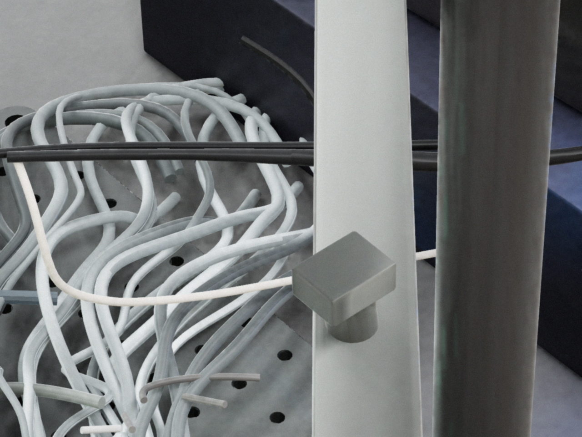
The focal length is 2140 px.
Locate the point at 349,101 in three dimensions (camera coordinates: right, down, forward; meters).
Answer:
(0.012, -0.024, 0.442)

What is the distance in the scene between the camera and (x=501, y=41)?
478 mm

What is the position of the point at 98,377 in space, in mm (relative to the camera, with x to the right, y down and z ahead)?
(-82, 67, 906)

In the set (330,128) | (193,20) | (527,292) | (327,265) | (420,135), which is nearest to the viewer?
(327,265)

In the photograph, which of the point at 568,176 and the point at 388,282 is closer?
the point at 388,282

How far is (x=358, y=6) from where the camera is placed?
0.46 meters

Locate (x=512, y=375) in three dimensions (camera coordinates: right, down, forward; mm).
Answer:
(58, 41, 558)

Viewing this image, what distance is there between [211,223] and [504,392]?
1.305 feet

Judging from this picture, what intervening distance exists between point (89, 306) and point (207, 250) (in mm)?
104

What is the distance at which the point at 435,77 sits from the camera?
937 mm

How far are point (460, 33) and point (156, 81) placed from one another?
0.61 metres

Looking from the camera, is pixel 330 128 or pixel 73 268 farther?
pixel 73 268

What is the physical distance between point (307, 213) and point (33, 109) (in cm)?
15.8

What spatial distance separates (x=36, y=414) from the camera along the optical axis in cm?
87.6

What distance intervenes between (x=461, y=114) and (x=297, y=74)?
15.19 inches

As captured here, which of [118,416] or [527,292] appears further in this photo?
[118,416]

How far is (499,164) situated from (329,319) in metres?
0.13

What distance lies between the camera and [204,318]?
921 mm

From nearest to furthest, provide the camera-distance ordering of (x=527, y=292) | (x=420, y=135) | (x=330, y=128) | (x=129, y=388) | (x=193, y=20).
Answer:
1. (x=330, y=128)
2. (x=527, y=292)
3. (x=129, y=388)
4. (x=420, y=135)
5. (x=193, y=20)

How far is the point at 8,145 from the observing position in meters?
0.99

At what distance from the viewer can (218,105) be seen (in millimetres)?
1029

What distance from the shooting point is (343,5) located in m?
0.46

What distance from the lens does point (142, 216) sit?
0.95m
